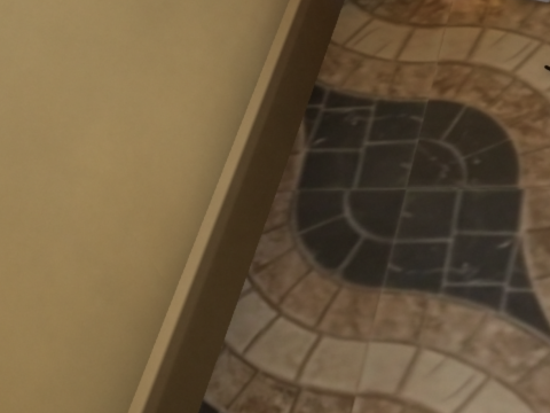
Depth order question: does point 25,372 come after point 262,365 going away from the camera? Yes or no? no
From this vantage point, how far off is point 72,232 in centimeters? 96.5 centimeters
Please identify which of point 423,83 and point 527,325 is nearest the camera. point 527,325
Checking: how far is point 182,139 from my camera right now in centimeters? 111.6 centimeters
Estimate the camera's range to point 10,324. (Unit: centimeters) 89.8 centimeters
